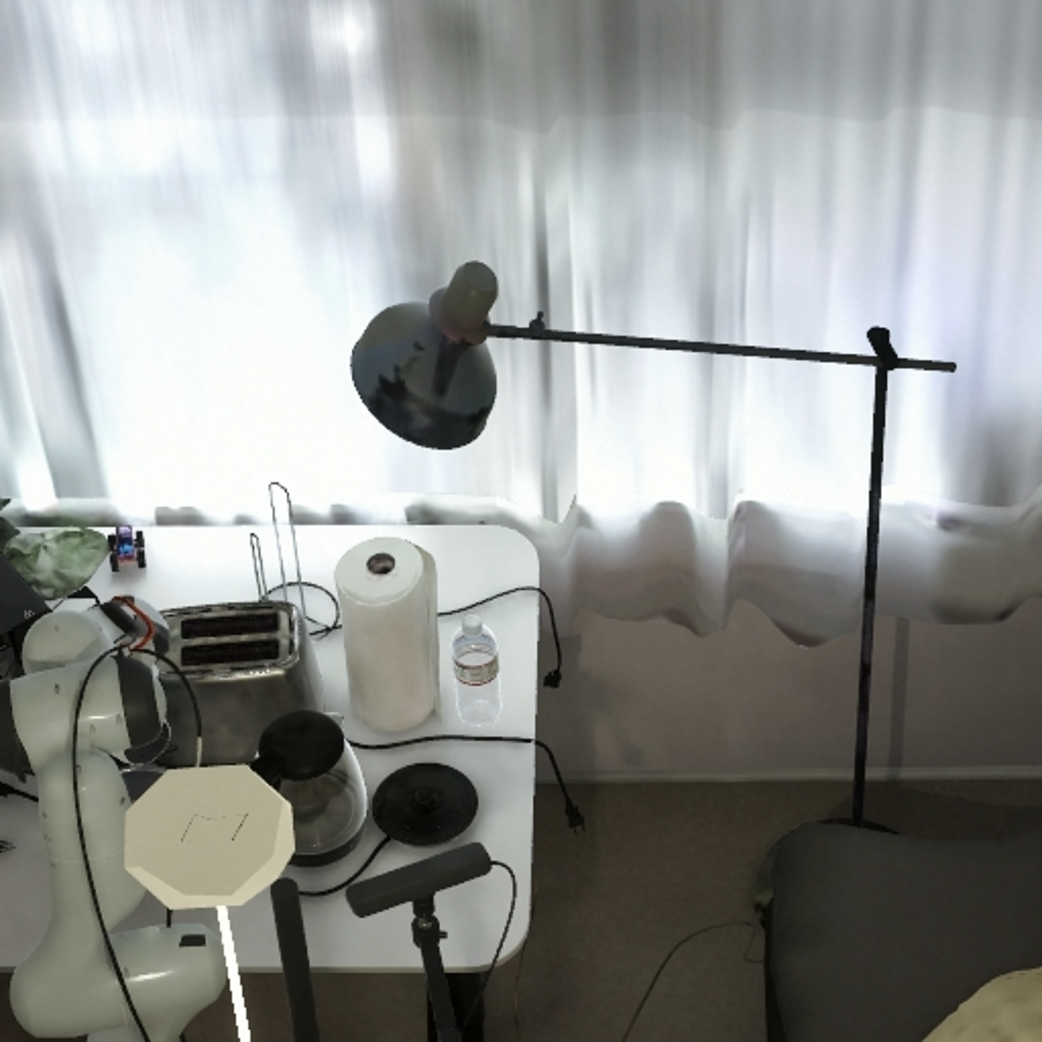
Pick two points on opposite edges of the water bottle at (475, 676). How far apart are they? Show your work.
True size ≈ 6.1 cm
Edge pixels: (454, 678), (498, 674)
Apparent size = √((498 - 454)² + (678 - 674)²) = 44 px
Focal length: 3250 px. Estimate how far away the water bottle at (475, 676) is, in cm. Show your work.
Depth = focal length · true size / apparent size = 3250 · 6.1 / 44 = 450.6 cm
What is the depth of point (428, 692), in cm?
455.6
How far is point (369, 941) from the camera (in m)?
4.33
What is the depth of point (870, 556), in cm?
470.0
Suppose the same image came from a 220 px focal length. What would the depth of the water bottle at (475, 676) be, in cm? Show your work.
Depth = focal length · true size / apparent size = 220 · 6.1 / 44 = 30.5 cm
